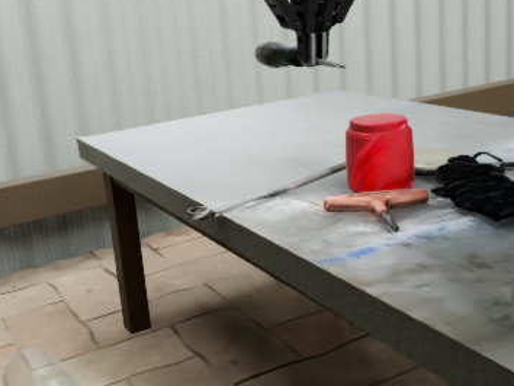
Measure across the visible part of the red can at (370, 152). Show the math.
Actual span ≈ 6.5 cm
Edges: (345, 154), (413, 151)
Span in pixels = √((413 − 345)² + (154 − 151)²) = 68 px
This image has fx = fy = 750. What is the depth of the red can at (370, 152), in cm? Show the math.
Depth = focal length × actual span ÷ span in pixels = 750 × 6.5 ÷ 68 = 71.7 cm
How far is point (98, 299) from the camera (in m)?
1.350
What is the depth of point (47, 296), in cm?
139.3
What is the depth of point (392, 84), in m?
1.830
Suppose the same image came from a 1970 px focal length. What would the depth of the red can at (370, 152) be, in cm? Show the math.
Depth = focal length × actual span ÷ span in pixels = 1970 × 6.5 ÷ 68 = 188.3 cm
